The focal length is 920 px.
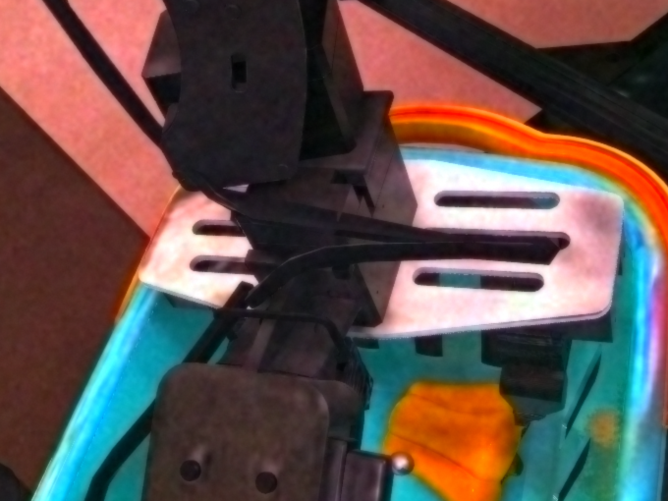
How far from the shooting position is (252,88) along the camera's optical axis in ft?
0.678

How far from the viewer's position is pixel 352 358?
36.7 centimetres

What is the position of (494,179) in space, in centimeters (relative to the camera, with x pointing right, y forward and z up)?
(4.9, 28.2, 2.2)

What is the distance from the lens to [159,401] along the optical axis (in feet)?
0.738

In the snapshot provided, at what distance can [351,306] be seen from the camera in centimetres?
24.2

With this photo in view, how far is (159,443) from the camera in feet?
0.733

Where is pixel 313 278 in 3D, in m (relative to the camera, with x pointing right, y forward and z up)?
(-0.005, 0.239, -0.007)

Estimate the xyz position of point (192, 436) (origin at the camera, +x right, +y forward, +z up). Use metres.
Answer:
(-0.035, 0.220, -0.045)

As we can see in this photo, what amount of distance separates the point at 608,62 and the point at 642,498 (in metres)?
0.353

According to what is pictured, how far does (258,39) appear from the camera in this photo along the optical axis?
19.6cm

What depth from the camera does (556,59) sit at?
0.528 metres

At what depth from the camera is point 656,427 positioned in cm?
26.2

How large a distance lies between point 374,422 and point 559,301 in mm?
185

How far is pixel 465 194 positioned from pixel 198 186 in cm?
9.2

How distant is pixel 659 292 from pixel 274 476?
0.482ft

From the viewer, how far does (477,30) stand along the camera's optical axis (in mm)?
562

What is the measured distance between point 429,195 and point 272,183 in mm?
64

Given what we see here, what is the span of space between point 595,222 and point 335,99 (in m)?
0.087
